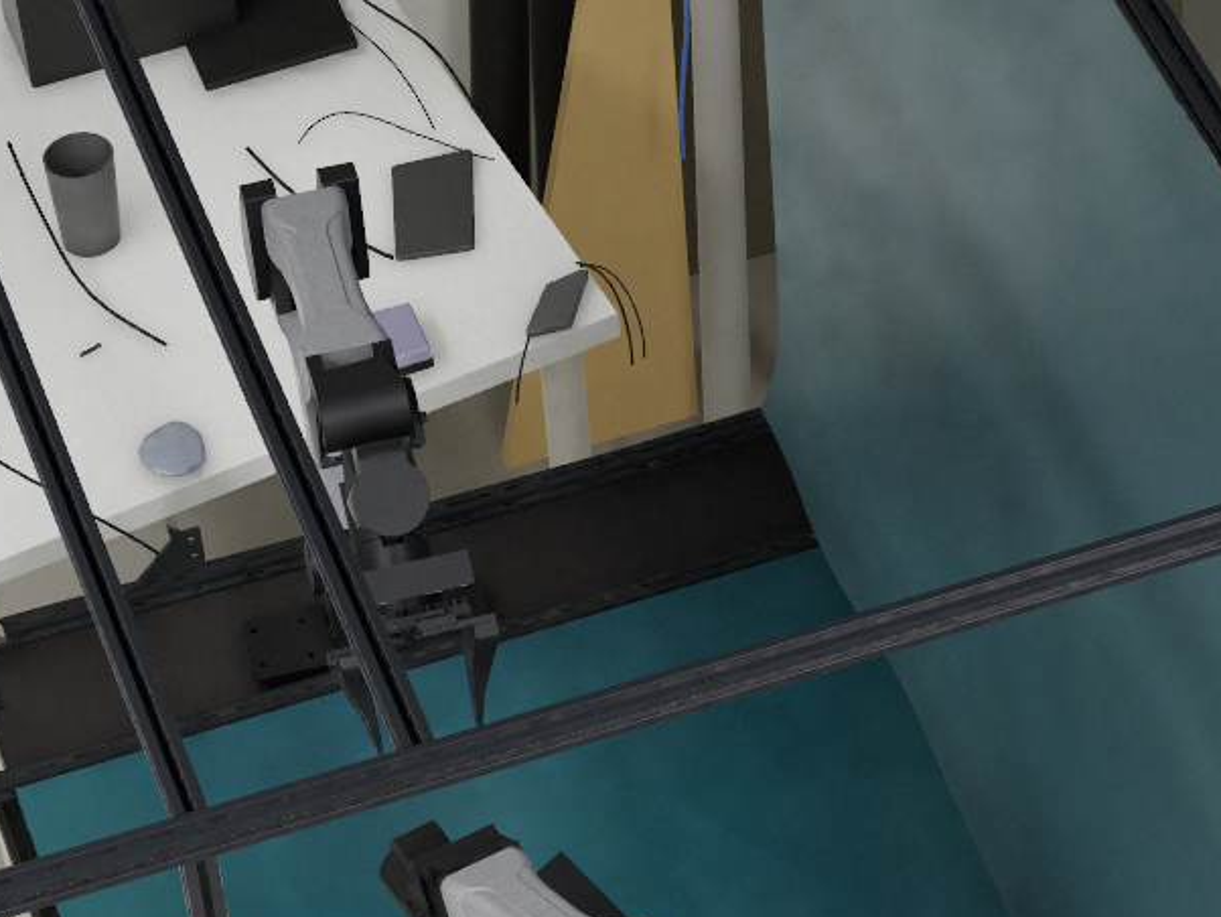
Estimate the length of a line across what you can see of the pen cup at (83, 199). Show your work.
Real span ≈ 11.1 cm
Edges: (74, 132), (92, 257)
Span in the image = √((92 − 74)² + (257 − 132)²) = 126 px
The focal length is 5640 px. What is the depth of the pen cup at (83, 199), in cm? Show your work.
Depth = focal length × real span / span in the image = 5640 × 11.1 / 126 = 496.9 cm
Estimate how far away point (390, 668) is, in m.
3.197
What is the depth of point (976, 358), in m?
4.095
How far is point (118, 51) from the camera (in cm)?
356.8
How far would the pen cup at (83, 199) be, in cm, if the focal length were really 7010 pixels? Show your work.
Depth = focal length × real span / span in the image = 7010 × 11.1 / 126 = 617.5 cm
